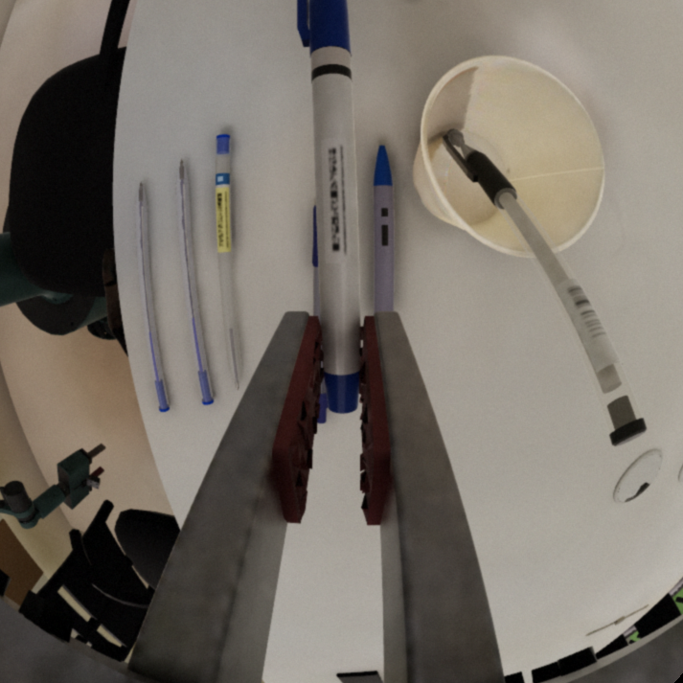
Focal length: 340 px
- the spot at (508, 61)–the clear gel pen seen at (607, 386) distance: 10 cm.
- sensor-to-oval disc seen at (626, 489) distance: 22 cm.
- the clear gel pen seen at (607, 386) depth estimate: 6 cm.
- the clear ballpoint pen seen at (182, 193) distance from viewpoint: 15 cm.
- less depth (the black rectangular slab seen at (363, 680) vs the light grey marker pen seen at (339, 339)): The light grey marker pen.
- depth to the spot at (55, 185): 39 cm.
